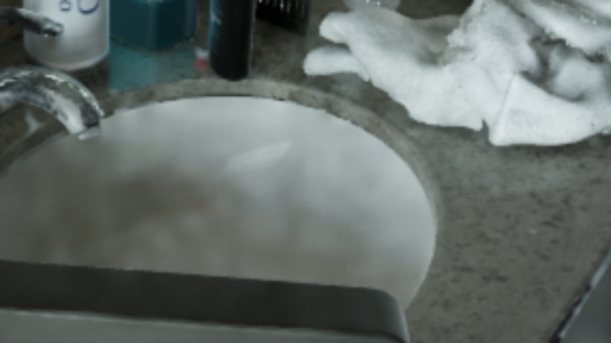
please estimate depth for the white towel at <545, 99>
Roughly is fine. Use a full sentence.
Relative to the camera, the white towel at <545, 99> sits at a depth of 120 cm.
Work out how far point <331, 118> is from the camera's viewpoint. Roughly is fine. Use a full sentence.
Point <331, 118> sits 128 cm from the camera.
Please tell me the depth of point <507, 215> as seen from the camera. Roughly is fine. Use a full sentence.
Point <507, 215> lies at roughly 115 cm from the camera.
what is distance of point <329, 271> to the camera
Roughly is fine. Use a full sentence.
Seen from the camera, point <329, 271> lies at a depth of 125 cm.
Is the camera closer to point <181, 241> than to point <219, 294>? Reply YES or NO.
NO
